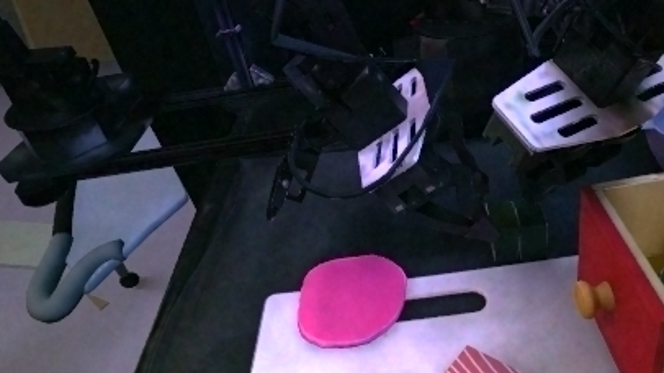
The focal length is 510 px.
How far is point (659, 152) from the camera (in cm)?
46.8
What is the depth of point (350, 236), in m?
0.485
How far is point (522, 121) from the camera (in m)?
0.290
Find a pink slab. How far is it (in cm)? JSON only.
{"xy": [340, 296], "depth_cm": 40.8}
